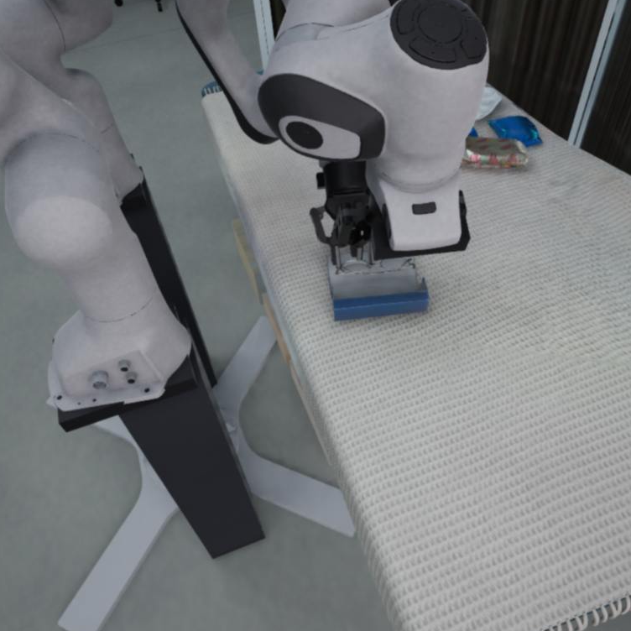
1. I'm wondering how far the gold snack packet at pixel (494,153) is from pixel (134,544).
1.27 m
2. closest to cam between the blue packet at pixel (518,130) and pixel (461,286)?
pixel (461,286)
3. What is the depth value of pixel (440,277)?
0.98 m
